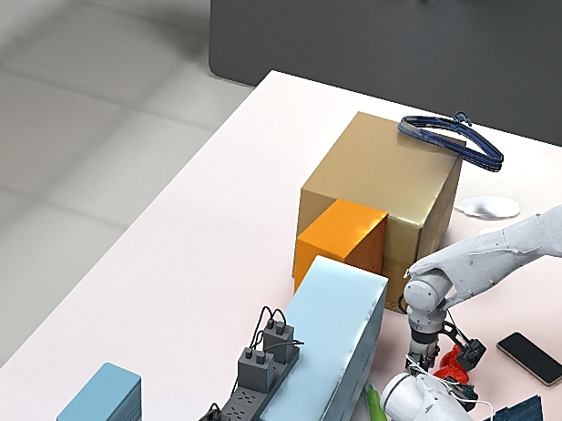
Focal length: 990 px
Prompt: In this image, is the charger at pixel (259,367) over 3.2 m away from the camera? Yes or no?
Response: no

Prompt: what is distance of the flat white disc at pixel (485,205) to the camera
Response: 2.74 m

Prompt: What's the depth of the black phone at pixel (545,374) in this frame?
Response: 2.24 m

